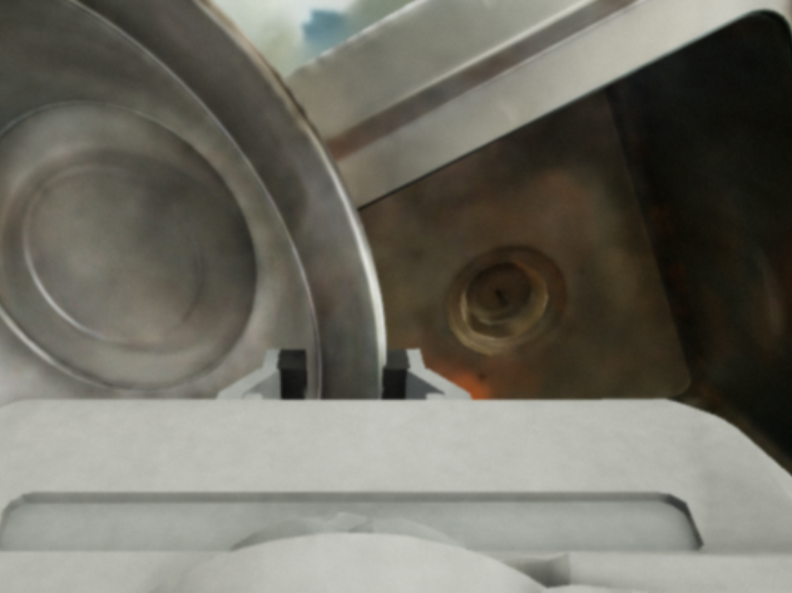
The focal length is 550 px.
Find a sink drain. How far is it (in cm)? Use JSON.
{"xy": [495, 309], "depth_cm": 56.7}
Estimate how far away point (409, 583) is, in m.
0.069
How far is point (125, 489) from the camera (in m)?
0.121
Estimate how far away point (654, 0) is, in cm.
26.4
